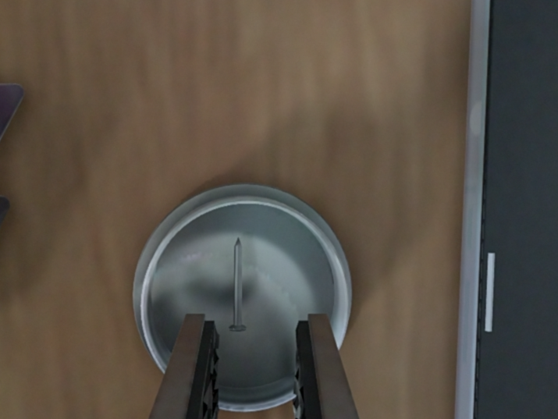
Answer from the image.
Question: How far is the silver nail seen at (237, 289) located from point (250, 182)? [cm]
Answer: about 2.8 centimetres

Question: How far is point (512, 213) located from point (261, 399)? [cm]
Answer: about 8.0 centimetres

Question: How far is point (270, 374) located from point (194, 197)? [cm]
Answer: about 5.1 centimetres

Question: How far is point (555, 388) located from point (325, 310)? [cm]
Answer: about 6.3 centimetres

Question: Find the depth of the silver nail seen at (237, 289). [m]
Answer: about 0.144 metres

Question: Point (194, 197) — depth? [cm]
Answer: about 14.4 centimetres

